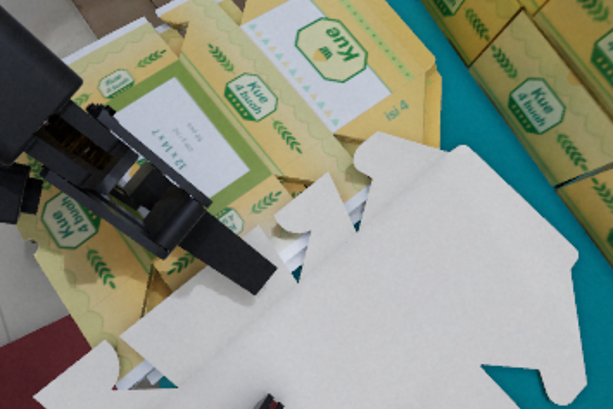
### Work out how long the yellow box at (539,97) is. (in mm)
around 140 mm

